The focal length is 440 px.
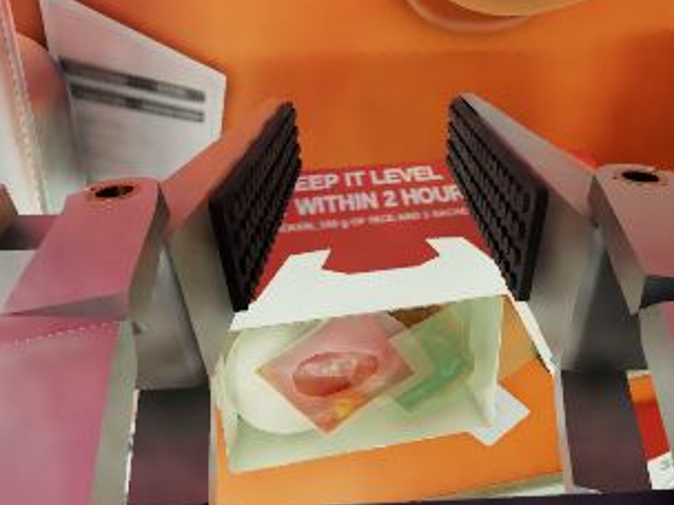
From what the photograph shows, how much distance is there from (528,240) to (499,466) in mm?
392

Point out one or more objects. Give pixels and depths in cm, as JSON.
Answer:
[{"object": "red sauce sachet", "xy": [355, 379], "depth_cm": 26.8}, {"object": "green sauce sachet", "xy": [473, 331], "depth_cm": 25.8}]

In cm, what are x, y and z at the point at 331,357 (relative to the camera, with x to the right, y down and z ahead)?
(0.0, 6.3, 26.3)

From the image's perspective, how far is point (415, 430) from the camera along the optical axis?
0.974ft

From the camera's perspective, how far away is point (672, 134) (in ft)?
0.901

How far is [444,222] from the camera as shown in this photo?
146 mm

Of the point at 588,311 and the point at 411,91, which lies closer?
the point at 588,311

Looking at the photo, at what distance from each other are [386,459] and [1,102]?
33.9 cm

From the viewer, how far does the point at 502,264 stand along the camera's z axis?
7.5cm

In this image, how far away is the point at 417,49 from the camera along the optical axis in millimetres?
245

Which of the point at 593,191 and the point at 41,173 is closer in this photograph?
the point at 593,191

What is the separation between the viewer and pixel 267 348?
10.61 inches

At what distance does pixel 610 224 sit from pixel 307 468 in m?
0.365

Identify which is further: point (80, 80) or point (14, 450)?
point (80, 80)

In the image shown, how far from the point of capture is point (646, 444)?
0.338 m

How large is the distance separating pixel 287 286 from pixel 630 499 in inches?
7.88

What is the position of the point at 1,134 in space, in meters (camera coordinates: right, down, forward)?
(-0.103, -0.037, 0.154)

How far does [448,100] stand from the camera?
0.841 feet
